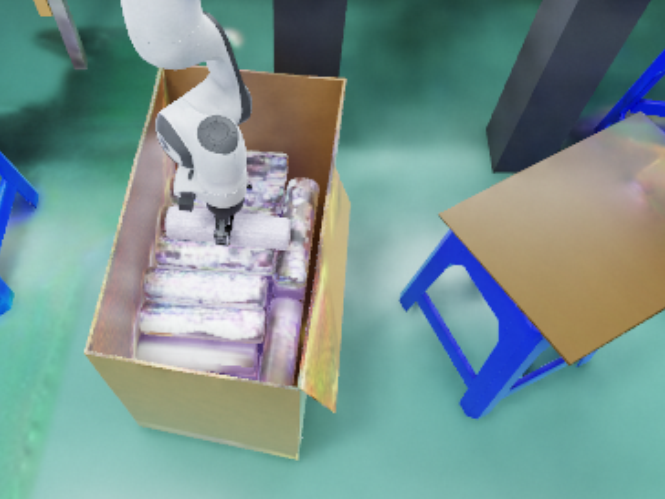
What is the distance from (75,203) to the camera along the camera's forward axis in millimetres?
1870

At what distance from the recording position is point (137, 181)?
136.1cm

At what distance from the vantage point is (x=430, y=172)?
197.7 centimetres

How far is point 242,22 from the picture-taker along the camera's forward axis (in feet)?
7.087

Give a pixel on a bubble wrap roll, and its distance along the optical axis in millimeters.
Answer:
[262,233], 1464 millimeters

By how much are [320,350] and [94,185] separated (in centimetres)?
93.9

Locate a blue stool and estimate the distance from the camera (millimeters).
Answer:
(525, 348), 1373 millimeters

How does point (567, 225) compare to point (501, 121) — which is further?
point (501, 121)

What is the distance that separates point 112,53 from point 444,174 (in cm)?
100.0

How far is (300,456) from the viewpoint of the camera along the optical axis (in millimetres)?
1636

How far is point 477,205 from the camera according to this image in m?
1.410

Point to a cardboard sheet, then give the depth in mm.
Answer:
[634,225], 1413 mm

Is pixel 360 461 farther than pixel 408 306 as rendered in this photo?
No

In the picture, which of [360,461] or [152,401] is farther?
[360,461]

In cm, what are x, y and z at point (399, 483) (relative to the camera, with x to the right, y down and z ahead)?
(14.6, 51.4, 162.6)

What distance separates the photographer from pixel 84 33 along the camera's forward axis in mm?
2108

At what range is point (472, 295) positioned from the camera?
6.010 feet

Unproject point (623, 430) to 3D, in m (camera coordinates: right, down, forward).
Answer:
(0.664, 0.413, 1.711)

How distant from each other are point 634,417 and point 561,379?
0.180 metres

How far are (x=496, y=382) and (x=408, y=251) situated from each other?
0.464 m
